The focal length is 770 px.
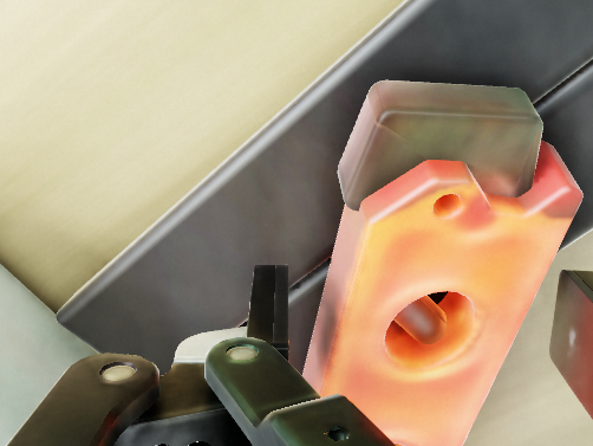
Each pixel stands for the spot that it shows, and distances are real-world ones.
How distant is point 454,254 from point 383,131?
0.098ft

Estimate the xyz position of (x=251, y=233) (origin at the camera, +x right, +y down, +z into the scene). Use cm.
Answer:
(-1.0, 0.2, 17.3)

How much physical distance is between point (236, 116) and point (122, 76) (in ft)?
0.087

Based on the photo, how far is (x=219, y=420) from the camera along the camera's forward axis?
0.117m

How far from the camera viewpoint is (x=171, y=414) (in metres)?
0.114

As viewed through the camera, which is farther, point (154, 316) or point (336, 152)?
point (154, 316)

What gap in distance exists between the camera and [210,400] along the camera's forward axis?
11.8 cm

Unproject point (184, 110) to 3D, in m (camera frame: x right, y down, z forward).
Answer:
(-0.025, -0.025, 0.175)

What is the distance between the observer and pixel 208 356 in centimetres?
12.0

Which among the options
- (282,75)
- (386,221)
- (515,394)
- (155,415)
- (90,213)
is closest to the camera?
(155,415)

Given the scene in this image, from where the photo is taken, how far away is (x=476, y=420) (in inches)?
8.72

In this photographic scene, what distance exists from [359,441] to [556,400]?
0.141m

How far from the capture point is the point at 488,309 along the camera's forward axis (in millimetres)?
162

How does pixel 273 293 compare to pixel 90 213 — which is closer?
pixel 273 293

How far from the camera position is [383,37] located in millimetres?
148

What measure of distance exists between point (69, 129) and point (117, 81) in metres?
0.018

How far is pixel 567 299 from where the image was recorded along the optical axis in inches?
6.36
